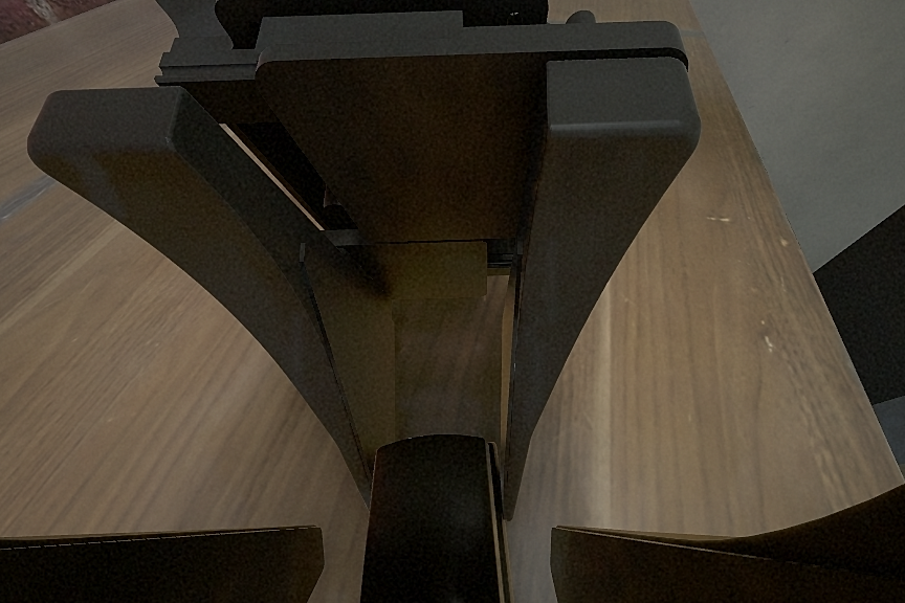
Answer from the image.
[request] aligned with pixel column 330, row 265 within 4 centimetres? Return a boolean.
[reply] false
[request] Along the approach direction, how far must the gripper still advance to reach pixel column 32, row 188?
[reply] 15.1 centimetres
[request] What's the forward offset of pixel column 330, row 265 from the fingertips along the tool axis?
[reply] 1.0 centimetres
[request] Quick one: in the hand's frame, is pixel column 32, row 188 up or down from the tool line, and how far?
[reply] 11.2 centimetres up
